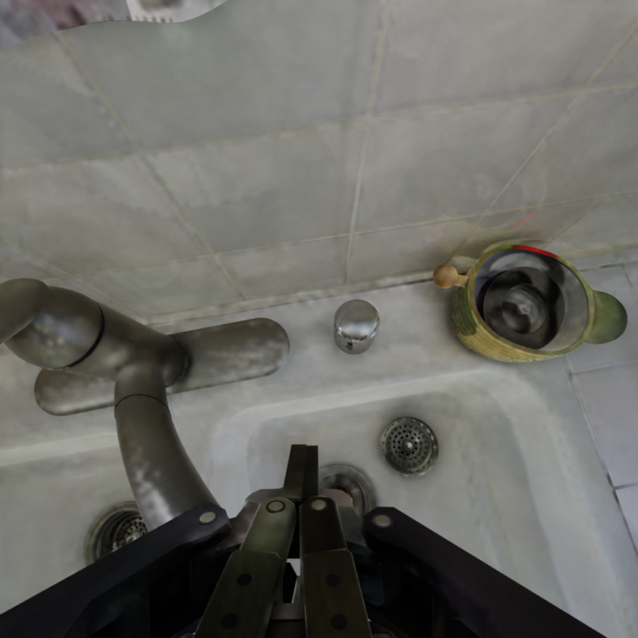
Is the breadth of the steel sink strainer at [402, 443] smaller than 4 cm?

No.

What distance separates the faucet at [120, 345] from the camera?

About 23.7 cm.

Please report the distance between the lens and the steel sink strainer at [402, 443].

It's about 51.9 cm away.

